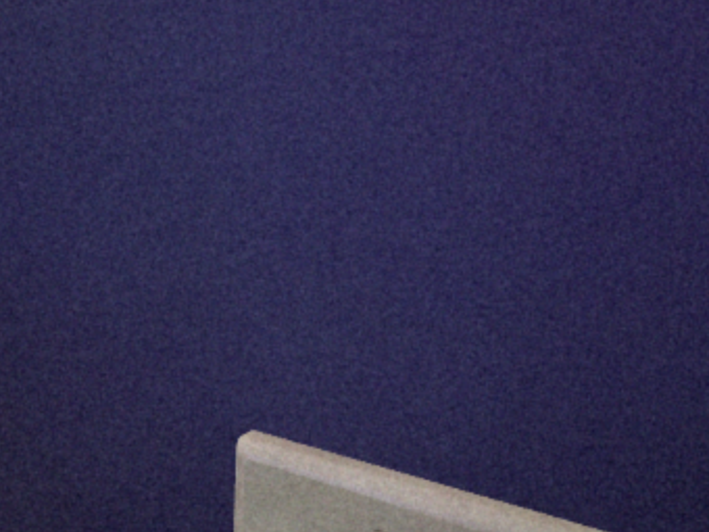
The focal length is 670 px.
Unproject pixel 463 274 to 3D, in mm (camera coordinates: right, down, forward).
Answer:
(21, 2, 133)

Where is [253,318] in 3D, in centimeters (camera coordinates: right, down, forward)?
(-2.5, 1.2, 15.8)

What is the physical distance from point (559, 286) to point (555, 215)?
1.3 cm

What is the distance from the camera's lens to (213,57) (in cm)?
15.8

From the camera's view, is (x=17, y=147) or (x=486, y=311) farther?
(x=17, y=147)

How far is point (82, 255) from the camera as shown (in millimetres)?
186

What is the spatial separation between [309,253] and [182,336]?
4.5 centimetres

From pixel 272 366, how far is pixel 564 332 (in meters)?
0.066

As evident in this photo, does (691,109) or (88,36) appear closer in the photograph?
(691,109)

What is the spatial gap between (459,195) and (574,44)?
0.032 meters

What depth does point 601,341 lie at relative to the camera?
4.84 inches

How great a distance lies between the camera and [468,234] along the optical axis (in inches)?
5.22

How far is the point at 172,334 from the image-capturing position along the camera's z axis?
17.1 cm

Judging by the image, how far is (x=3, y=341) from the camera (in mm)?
208

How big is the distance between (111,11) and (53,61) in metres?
0.027

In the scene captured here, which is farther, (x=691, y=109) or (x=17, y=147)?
(x=17, y=147)

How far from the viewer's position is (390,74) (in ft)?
0.451

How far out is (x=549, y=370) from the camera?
127 millimetres

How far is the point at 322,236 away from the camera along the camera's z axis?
0.485ft

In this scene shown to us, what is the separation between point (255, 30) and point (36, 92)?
0.271 ft

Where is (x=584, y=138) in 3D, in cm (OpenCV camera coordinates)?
(3.9, -2.2, 12.2)
